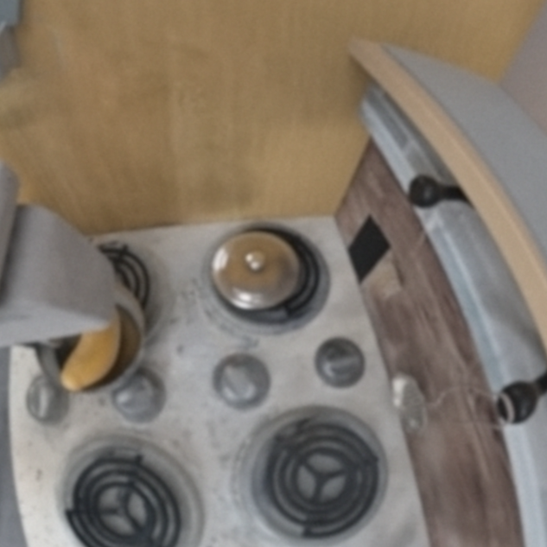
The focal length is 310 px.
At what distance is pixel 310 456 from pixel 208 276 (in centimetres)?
18.5

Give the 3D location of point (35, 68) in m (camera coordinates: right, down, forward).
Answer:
(-0.169, -0.142, 0.142)

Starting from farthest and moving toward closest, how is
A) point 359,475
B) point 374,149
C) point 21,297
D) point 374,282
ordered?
1. point 374,282
2. point 374,149
3. point 359,475
4. point 21,297

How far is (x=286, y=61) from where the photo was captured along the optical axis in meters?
0.19

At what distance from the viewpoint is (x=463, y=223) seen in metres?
0.15

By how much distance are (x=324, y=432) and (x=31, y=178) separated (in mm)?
347

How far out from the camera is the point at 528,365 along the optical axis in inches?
4.29

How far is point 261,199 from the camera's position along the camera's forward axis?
0.32m

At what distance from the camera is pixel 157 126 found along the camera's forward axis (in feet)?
0.72

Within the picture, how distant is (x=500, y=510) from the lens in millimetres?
127

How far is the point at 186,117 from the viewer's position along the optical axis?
0.723 ft

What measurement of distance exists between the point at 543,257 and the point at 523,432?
0.297 ft

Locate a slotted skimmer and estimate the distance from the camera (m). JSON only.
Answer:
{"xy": [406, 404], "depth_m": 0.215}

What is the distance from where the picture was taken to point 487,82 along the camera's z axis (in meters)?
0.20

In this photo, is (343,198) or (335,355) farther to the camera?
(343,198)

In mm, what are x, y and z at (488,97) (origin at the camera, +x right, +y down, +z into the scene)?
(158, -133, 170)

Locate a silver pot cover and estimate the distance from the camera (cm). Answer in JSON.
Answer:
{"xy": [269, 267], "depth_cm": 29.0}

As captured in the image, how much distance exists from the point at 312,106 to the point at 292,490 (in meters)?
0.31

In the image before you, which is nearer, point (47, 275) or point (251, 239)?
point (47, 275)

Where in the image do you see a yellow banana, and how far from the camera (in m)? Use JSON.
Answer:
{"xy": [83, 365], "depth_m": 0.181}
